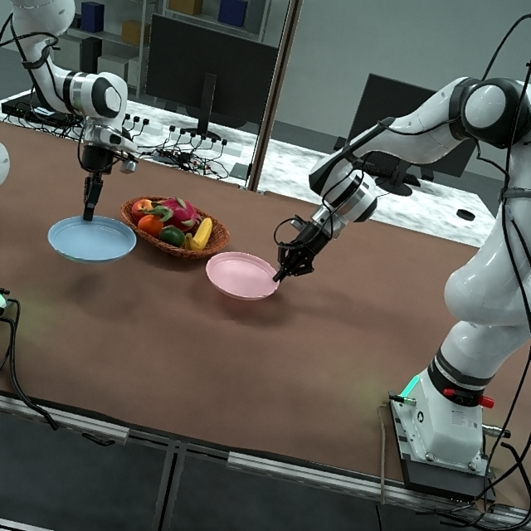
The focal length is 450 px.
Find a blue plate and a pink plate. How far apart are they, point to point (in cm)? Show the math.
Blue plate: at (104, 235), depth ≈ 114.5 cm
Pink plate: at (242, 284), depth ≈ 119.7 cm
Gap across the image ≈ 37.0 cm
Depth gap = 119.7 − 114.5 = 5.2 cm
Distance = √(gap across the image² + depth gap²) = √(37.0² + 5.2²) = 37.4 cm
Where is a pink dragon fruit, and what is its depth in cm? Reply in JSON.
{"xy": [170, 213], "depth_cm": 129.6}
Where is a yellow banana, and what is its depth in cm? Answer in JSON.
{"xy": [194, 242], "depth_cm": 126.4}
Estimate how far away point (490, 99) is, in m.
0.732
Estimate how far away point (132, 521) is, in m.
1.413
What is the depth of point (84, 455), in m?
1.549
